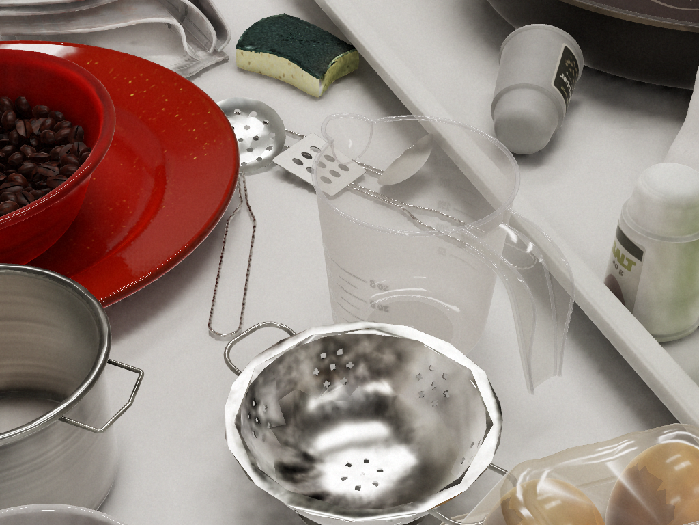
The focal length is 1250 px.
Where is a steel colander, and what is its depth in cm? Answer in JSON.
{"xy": [301, 443], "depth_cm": 48.5}
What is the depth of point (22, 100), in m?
0.631
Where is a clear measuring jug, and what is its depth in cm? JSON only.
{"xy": [404, 179], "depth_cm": 54.7}
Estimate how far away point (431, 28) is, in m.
0.761
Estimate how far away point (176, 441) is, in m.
0.499
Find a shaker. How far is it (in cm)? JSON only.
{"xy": [551, 71], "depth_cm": 64.6}
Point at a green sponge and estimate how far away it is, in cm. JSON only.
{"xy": [312, 53], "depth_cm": 71.3}
